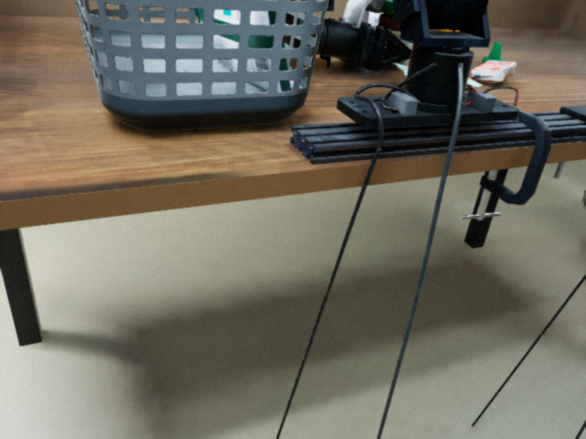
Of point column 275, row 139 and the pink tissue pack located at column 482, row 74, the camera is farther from the pink tissue pack located at column 482, row 74.
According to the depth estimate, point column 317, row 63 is 880 mm from the camera.
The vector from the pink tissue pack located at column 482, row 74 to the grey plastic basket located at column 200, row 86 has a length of 489 mm.
